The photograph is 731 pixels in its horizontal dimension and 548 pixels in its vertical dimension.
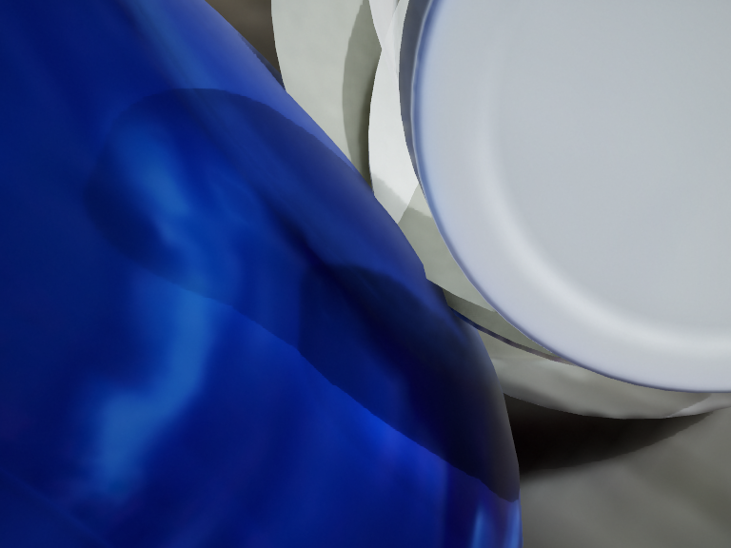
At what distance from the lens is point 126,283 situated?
347 millimetres

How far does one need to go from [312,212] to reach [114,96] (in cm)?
4.6

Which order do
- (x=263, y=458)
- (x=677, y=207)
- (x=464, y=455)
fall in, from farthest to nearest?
(x=464, y=455) → (x=263, y=458) → (x=677, y=207)

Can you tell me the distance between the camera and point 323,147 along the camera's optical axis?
388 mm

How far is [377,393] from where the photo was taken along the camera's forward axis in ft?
1.140

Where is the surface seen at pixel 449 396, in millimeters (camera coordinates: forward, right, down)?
(362, 16, 23)

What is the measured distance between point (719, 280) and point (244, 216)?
9.0 centimetres

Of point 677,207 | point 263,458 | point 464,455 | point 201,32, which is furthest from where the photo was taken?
point 201,32

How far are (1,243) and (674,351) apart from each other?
0.426 ft

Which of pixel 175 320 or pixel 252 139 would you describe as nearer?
pixel 175 320

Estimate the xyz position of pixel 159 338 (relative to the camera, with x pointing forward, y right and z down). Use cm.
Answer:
(34.2, -3.7, 1.2)

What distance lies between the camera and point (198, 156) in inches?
14.12

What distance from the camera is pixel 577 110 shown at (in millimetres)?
296

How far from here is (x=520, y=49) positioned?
0.290m

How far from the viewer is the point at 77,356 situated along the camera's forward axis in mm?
349

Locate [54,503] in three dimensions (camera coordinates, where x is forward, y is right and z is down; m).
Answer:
(0.353, -0.058, 0.043)

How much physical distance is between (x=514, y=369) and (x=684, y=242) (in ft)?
0.375

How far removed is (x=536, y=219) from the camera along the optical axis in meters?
0.305

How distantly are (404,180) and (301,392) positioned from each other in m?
0.081

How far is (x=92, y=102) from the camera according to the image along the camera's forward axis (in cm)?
36.7

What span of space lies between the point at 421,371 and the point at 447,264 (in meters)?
0.038

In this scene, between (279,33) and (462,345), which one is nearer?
(462,345)

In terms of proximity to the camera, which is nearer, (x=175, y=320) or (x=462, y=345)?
(x=175, y=320)
